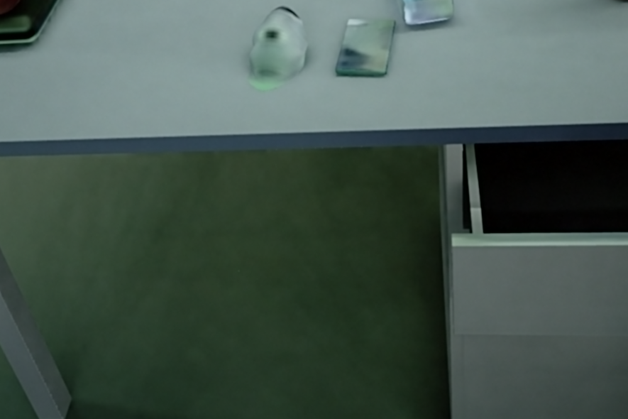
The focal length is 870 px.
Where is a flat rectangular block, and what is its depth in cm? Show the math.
Position in the image: (364, 45)
Edge pixels: (342, 42), (390, 51)
Size in the image = sqrt((390 - 342)^2 + (51 - 42)^2) = 49 px
True size: about 6.6 cm
Distance from the camera = focal length * true size / size in the image = 870 * 6.6 / 49 = 117.2 cm
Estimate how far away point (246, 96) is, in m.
1.071
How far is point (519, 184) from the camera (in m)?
1.073
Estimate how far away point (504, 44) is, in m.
1.082
